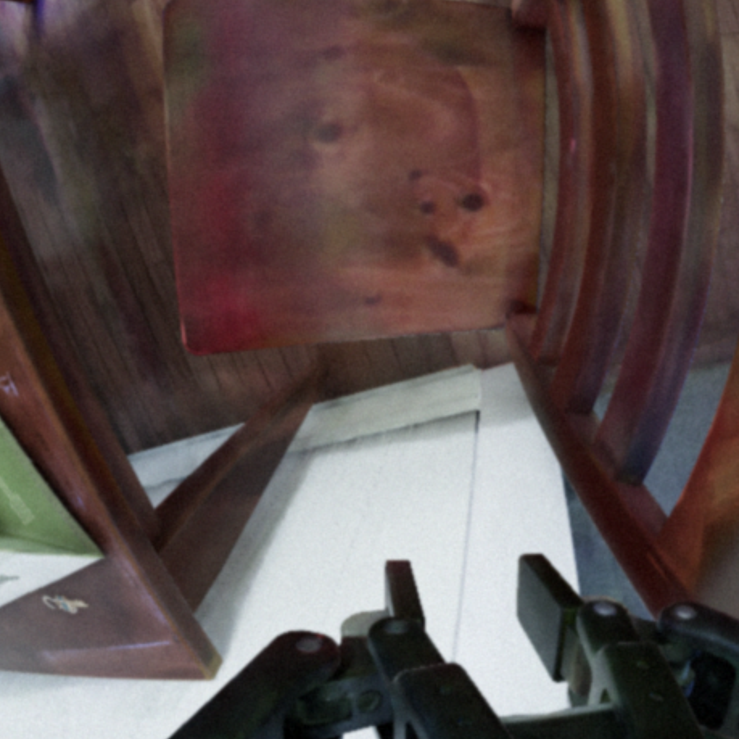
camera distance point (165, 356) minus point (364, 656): 119 cm.
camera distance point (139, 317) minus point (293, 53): 66 cm.
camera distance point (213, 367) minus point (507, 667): 85 cm.
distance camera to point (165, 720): 51 cm.
